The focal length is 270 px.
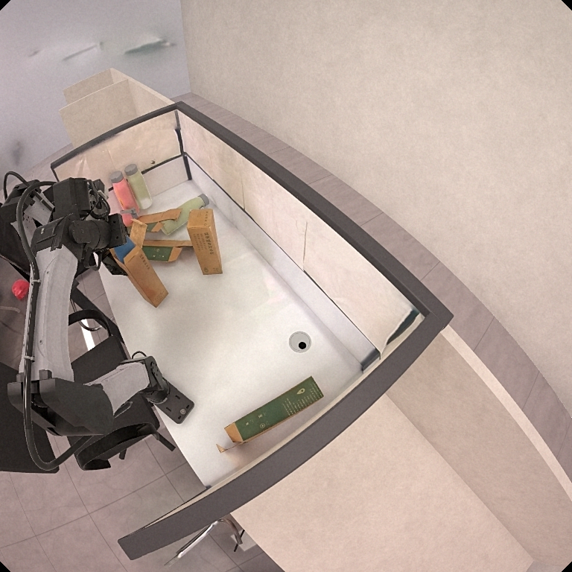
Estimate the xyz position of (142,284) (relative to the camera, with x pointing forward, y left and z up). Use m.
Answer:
(0.650, 0.376, 0.003)

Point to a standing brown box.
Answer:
(198,226)

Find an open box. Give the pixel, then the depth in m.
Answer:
(291,397), 0.567 m

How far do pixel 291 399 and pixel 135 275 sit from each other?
1.568 feet

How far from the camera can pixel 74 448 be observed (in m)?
0.242

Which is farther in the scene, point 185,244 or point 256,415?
point 185,244

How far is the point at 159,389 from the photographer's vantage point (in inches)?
21.16

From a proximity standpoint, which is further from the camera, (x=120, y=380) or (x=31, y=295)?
(x=120, y=380)

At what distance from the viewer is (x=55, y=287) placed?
259mm

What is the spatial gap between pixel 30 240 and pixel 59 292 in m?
0.580

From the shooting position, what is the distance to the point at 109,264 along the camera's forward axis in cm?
59.8

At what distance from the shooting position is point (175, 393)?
0.600 metres

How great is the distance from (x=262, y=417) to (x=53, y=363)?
1.408ft

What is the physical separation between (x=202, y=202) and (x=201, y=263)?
0.949 ft

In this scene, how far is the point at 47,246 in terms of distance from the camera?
266 mm

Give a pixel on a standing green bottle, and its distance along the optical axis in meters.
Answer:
(135, 186), 0.851 meters

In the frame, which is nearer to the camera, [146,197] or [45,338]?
[45,338]

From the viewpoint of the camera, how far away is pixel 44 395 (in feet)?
0.627

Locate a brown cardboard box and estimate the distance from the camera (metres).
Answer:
(153, 286), 0.690 metres

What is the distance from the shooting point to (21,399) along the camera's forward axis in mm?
184

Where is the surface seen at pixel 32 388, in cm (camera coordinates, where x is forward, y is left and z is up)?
(20.4, 29.4, -11.9)
